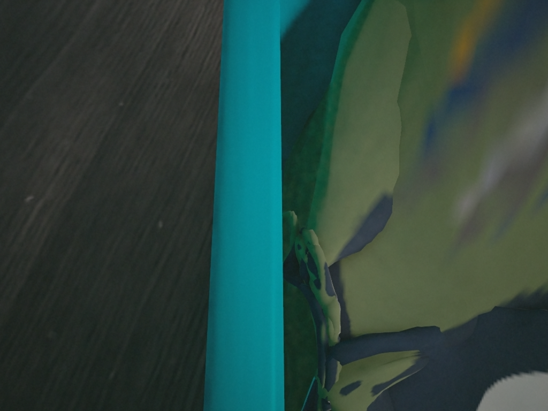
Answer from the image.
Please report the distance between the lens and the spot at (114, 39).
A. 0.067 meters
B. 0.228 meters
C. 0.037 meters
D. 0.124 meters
B
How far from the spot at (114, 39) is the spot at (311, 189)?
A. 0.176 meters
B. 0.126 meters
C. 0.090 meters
B
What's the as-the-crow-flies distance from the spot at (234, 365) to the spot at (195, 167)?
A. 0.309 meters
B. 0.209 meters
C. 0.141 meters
C
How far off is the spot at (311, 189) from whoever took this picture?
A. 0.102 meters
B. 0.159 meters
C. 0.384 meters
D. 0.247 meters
B
